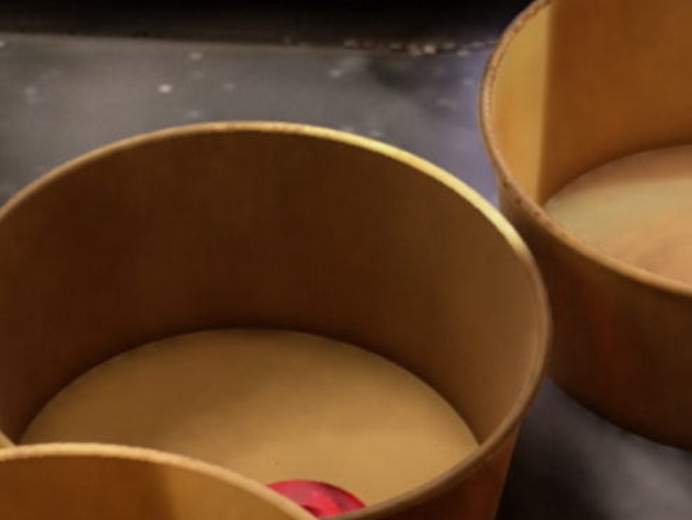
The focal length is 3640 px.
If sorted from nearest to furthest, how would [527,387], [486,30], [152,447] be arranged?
[527,387]
[152,447]
[486,30]

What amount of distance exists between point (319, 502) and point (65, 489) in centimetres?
9.4

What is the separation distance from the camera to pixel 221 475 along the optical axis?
30.27 inches

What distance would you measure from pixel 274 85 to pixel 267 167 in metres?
0.109

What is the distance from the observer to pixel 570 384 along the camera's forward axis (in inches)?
35.99

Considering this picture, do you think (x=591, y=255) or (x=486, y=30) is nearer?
(x=591, y=255)

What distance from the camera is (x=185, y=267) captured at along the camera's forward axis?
36.15 inches

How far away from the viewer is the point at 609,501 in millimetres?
892

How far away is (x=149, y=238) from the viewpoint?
0.909 meters

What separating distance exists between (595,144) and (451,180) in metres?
0.102

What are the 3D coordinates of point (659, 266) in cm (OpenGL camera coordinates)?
(8.2, -0.2, -95.2)

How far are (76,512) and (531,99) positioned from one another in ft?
0.713

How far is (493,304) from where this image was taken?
882mm

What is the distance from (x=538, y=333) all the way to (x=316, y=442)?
81mm

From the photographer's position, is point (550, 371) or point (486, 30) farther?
point (486, 30)

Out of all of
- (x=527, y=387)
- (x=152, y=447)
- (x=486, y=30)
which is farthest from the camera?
(x=486, y=30)

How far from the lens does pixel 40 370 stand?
0.902 meters

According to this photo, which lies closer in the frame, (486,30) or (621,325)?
(621,325)

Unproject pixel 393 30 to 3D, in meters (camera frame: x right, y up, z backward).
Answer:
(0.013, 0.065, -1.029)

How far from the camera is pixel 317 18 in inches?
40.65

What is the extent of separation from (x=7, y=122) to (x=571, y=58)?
0.158 metres

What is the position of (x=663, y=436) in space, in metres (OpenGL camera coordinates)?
(0.079, -0.044, -0.904)

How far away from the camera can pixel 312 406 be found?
91.1cm
